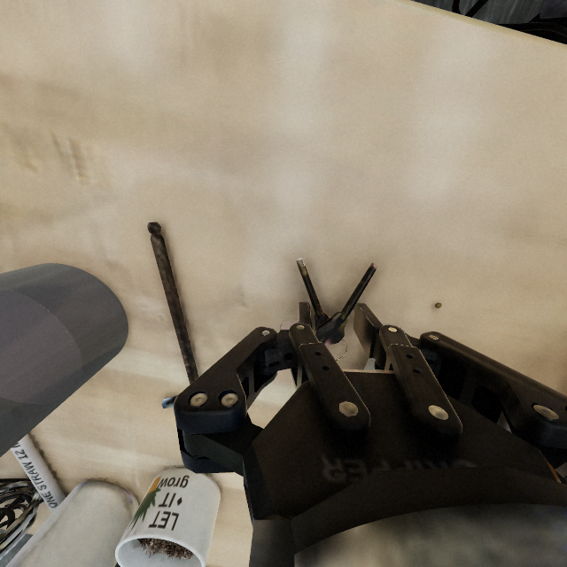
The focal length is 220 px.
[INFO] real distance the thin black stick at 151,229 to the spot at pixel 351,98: 15.0 centimeters.
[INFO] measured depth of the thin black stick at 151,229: 15.2 centimeters.
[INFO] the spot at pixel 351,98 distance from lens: 13.2 centimeters.
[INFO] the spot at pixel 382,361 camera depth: 12.0 centimeters.
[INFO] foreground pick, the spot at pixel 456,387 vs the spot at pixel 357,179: The spot at pixel 456,387.
